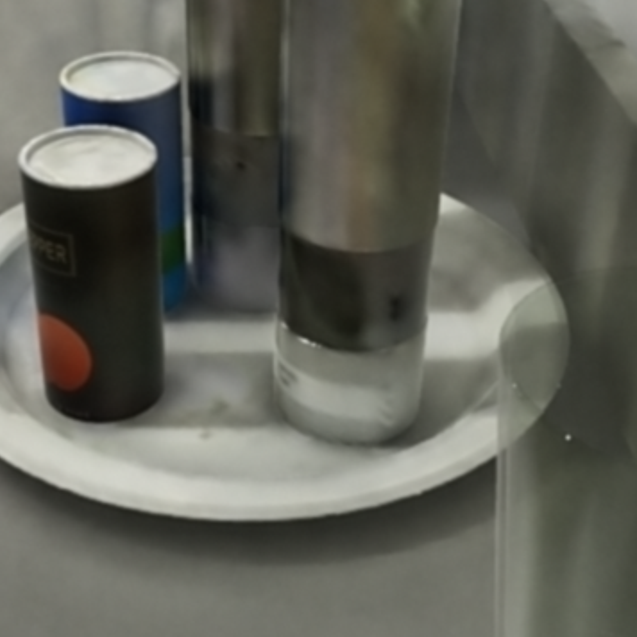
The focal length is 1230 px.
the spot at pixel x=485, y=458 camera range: 37.7 cm.
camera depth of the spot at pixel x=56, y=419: 40.8 cm.
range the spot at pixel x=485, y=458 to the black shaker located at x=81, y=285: 13.5 cm.
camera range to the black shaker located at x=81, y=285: 37.5 cm.
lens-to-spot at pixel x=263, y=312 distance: 46.2 cm.
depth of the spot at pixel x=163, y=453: 39.6 cm.
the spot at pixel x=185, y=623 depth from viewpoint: 34.1 cm.
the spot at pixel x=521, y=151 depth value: 53.0 cm.
